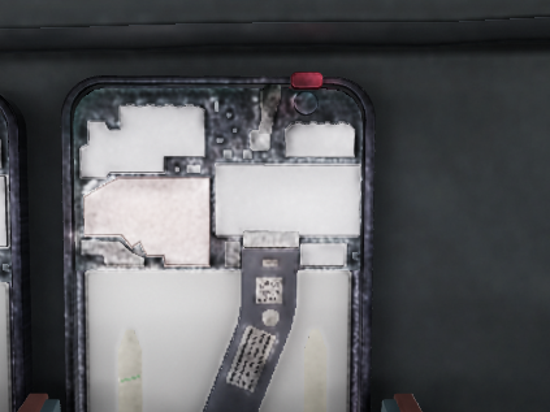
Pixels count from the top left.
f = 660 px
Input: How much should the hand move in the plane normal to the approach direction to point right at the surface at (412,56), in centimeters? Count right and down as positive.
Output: +4.8, -8.5
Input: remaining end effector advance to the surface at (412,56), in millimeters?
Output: 24
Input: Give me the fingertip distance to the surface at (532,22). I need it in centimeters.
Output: 11.7
